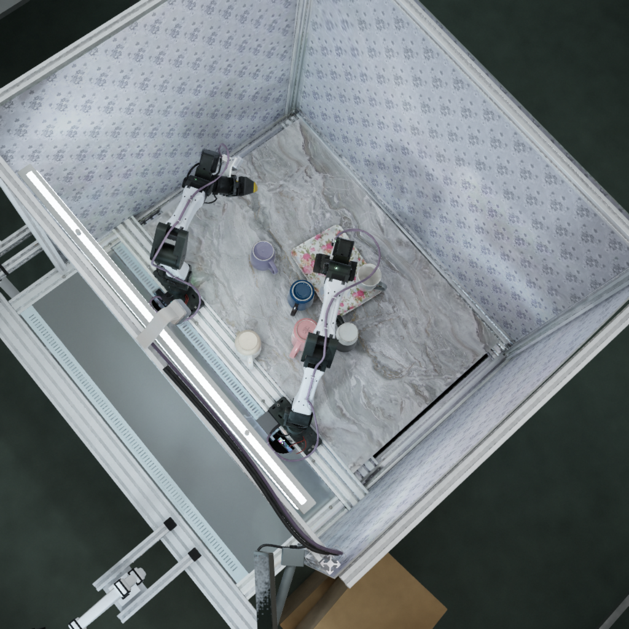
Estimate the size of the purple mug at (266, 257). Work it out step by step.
Physical size ≈ 9.1 cm
Edges: (250, 260), (275, 256)
Size in pixels = √((275 − 250)² + (260 − 256)²) = 25 px
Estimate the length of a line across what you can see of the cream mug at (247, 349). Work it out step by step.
Physical size ≈ 8.6 cm
Edges: (234, 349), (261, 349)
Size in pixels = 261 − 234 = 27 px
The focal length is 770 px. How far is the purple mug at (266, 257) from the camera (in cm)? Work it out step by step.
Depth = focal length × physical size ÷ size in pixels = 770 × 9.1 ÷ 25 = 280.3 cm
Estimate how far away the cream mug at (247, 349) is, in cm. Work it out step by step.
Depth = focal length × physical size ÷ size in pixels = 770 × 8.6 ÷ 27 = 245.3 cm
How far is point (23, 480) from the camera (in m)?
3.129
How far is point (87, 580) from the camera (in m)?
3.051
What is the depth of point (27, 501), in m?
3.108
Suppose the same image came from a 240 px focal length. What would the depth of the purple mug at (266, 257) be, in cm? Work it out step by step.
Depth = focal length × physical size ÷ size in pixels = 240 × 9.1 ÷ 25 = 87.4 cm
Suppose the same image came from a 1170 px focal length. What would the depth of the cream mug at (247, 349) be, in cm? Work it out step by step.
Depth = focal length × physical size ÷ size in pixels = 1170 × 8.6 ÷ 27 = 372.7 cm
